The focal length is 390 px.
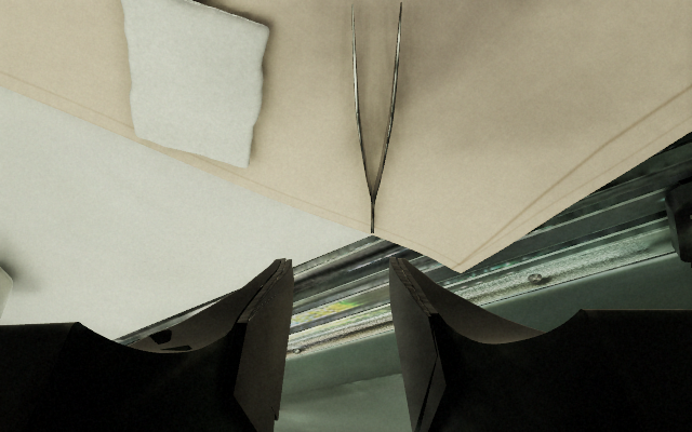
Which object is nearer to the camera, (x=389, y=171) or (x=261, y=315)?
(x=261, y=315)

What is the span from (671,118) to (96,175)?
0.961ft

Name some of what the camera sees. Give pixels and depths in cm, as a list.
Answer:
- silver tweezers [388, 126]: 17.7 cm

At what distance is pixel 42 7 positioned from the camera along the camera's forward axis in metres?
0.15

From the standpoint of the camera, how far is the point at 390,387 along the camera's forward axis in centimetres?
49.0

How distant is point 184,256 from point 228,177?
0.10 meters

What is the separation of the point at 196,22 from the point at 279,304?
0.11m

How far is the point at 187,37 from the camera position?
14.8 centimetres

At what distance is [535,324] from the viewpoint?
0.35 m

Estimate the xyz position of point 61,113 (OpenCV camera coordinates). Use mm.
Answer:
(-138, -49, 187)

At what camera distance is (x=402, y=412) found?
1.895ft

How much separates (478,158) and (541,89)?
0.04 metres

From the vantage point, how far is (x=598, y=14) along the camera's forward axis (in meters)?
0.15

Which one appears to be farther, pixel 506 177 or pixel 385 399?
pixel 385 399

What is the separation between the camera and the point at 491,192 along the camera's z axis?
22.0cm

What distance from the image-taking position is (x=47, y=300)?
334 millimetres

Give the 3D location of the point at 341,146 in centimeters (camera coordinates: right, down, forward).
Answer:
(-0.2, -3.5, 19.6)

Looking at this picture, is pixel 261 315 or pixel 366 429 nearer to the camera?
pixel 261 315
